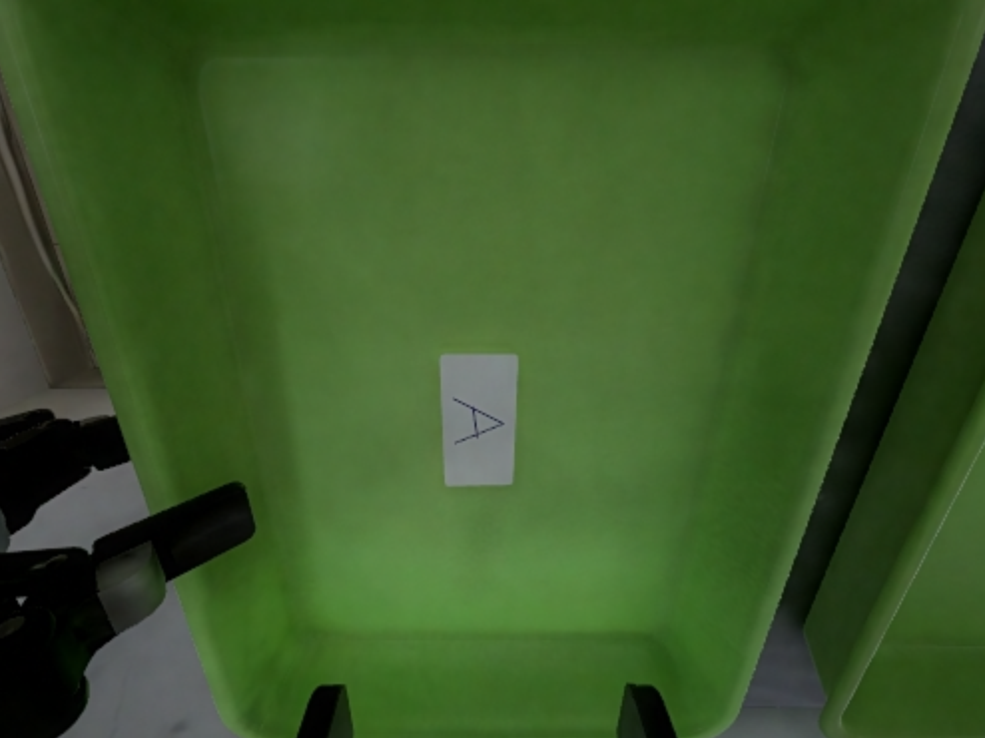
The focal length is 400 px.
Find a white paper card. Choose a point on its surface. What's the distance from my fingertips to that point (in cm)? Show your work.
Where the fingertips would meet: at (485, 684), depth ≈ 9.1 cm
White paper card: at (477, 427), depth ≈ 19.9 cm
Forward = object depth - fingertip depth = 19.9 - 9.1 = 10.8 cm
Right of the fingertips ≈ -0.2 cm
Down from the fingertips ≈ -3.7 cm
Distance = √(forward² + right² + down²) = √(10.8² + (-0.2)² + (-3.7)²) = 11.4 cm
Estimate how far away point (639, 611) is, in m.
0.25
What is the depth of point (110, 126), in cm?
13.0
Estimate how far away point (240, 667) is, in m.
0.21
